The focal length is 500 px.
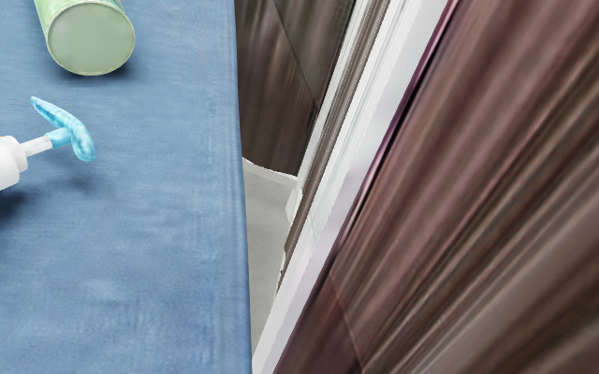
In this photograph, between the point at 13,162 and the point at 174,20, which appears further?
the point at 174,20

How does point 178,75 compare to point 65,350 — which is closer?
point 65,350

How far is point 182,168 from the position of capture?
37.1 cm

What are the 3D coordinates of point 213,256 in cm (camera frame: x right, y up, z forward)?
(-5.6, -4.5, 32.3)

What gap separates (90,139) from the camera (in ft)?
1.04

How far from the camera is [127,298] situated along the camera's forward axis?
11.35 inches

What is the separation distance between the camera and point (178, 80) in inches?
17.51

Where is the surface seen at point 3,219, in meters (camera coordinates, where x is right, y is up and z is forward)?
(-0.182, -0.020, 0.305)

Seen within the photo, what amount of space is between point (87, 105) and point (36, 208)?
0.11m

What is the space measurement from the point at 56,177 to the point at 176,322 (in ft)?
0.45

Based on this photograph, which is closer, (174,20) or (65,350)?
(65,350)

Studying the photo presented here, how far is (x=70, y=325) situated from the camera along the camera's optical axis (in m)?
0.27

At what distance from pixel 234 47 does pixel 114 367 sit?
0.35m

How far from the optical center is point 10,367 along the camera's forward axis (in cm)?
24.8

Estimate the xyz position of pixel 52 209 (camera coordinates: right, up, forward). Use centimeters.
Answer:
(-15.8, -1.5, 31.8)

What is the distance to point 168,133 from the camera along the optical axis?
39.4cm

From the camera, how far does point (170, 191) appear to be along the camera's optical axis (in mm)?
353

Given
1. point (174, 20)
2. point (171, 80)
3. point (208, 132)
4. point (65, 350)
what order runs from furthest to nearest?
point (174, 20) → point (171, 80) → point (208, 132) → point (65, 350)

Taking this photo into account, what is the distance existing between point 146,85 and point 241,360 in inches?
10.17

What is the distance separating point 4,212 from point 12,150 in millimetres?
44

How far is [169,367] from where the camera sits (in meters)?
0.27

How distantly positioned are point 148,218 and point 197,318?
0.266 feet

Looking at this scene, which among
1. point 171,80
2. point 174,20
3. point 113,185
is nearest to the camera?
point 113,185
